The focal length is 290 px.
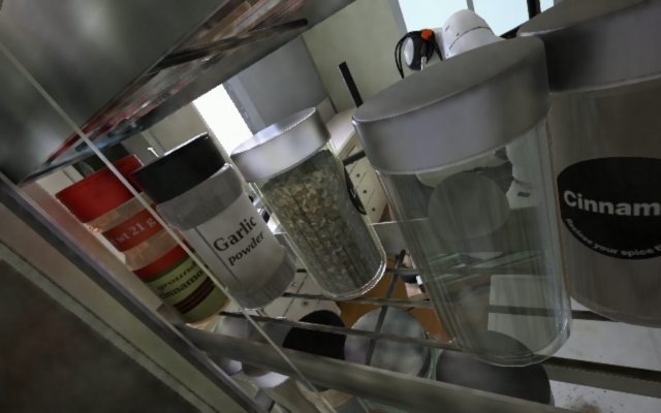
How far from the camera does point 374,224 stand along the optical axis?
0.167m

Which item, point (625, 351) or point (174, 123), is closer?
point (625, 351)

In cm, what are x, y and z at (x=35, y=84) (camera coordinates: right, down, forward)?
(-6.6, -2.7, 6.5)

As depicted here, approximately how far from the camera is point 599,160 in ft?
0.218

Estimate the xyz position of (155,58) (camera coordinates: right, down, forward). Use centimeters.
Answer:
(-3.1, -2.6, 5.0)

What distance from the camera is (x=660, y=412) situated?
0.452m

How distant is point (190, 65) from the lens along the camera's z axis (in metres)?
0.100

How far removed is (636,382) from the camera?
0.541 ft

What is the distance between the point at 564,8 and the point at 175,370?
0.919 feet

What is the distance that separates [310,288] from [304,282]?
0.077 m

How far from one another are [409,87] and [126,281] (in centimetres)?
21.6

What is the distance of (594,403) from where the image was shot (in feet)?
1.617

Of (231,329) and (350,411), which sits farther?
(231,329)

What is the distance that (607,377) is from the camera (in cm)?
17.2

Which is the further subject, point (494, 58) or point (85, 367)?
point (85, 367)

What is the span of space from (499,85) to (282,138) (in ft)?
0.246

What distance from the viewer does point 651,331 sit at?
1.750 feet

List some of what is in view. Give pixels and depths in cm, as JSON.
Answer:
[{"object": "glass jar", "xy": [477, 262], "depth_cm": 7.1}, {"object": "silver lid jar", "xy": [340, 252], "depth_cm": 13.3}, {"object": "black lid jar", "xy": [237, 243], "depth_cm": 15.7}]
